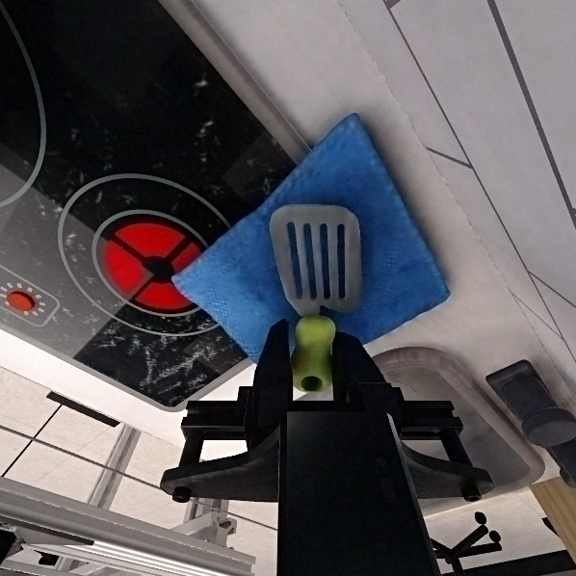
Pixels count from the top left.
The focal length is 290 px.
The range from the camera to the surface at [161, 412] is 222 millimeters.
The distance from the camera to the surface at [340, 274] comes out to 137 millimeters.
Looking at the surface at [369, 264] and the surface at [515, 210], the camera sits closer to the surface at [515, 210].
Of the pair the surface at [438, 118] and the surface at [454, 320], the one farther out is the surface at [454, 320].
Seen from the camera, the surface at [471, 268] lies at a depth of 151 millimeters.
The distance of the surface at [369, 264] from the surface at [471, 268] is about 59 millimeters.
